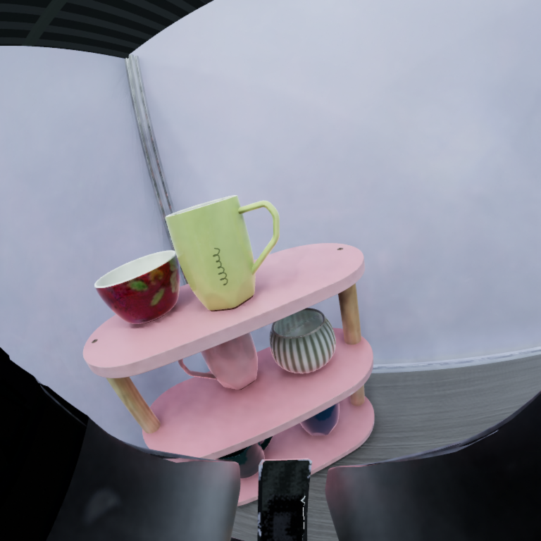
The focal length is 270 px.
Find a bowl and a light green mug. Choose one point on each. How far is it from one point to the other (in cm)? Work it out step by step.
Bowl: at (122, 287), depth ≈ 26.3 cm
Light green mug: at (196, 237), depth ≈ 25.1 cm
Difference across the image ≈ 10.1 cm
Depth difference = 26.3 - 25.1 = 1.2 cm
Total distance = sqrt(difference across the image^2 + depth difference^2) = sqrt(10.1^2 + 1.2^2) = 10.2 cm
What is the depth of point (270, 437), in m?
0.436
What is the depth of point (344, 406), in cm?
50.1
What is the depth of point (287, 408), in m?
0.341
